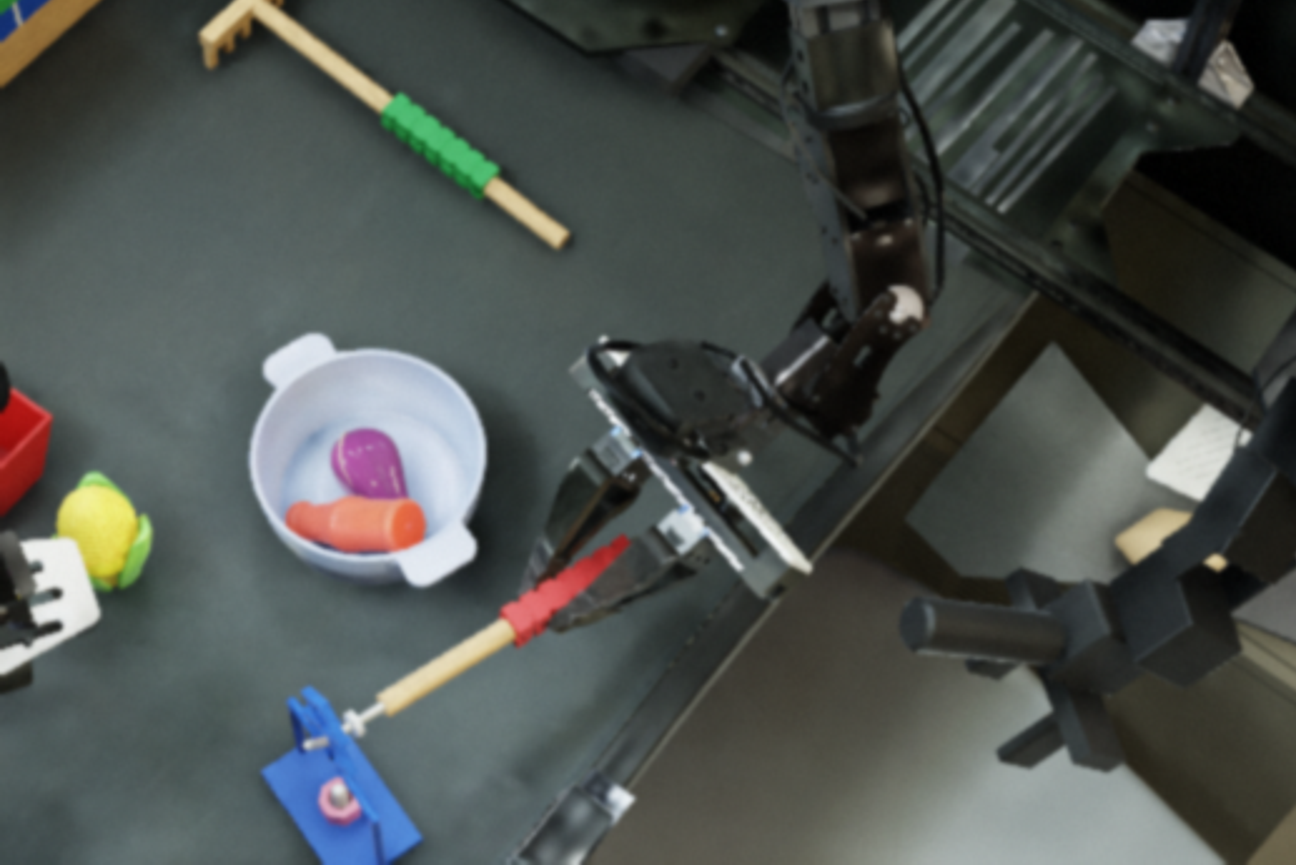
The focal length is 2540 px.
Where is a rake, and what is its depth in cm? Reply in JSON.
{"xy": [465, 164], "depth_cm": 143.8}
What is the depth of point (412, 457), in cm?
136.4
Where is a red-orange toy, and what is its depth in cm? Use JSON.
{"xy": [384, 522], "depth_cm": 128.0}
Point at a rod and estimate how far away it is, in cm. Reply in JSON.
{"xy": [525, 620], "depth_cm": 123.0}
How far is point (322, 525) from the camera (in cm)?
130.5
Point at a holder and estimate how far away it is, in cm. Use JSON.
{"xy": [389, 838], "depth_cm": 125.7}
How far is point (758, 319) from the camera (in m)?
1.431
